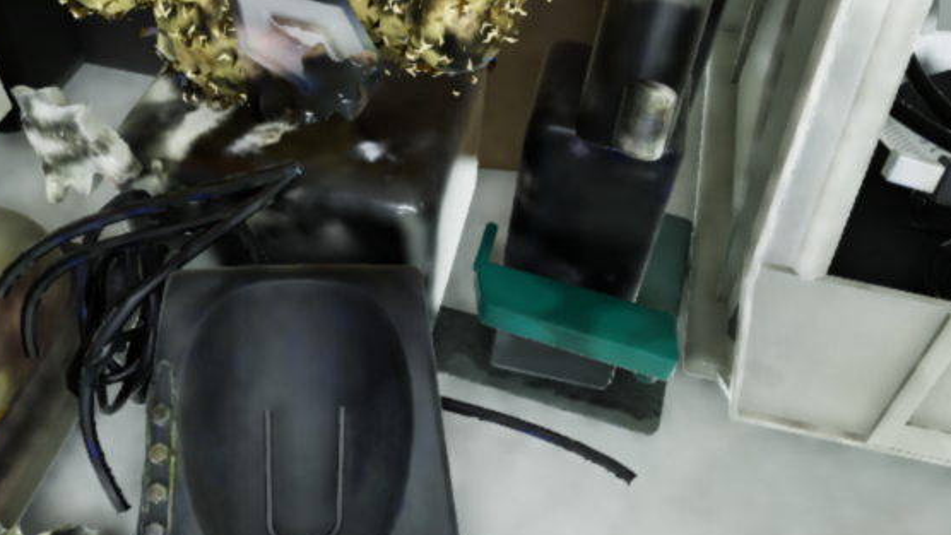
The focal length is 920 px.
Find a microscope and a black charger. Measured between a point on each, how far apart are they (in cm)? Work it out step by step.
Microscope: pixel (584, 334), depth ~ 26.3 cm
Black charger: pixel (296, 532), depth ~ 23.3 cm
Difference in the image plane ~ 9.3 cm
Depth difference = 26.3 - 23.3 = 3.0 cm
Total distance = sqrt(difference in the image plane**2 + depth difference**2) = sqrt(9.3**2 + 3.0**2) = 9.8 cm
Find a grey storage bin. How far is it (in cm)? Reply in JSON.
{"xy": [765, 241], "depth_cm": 21.3}
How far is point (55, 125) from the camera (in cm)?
23.6
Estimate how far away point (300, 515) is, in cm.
23.4
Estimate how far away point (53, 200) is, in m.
0.252
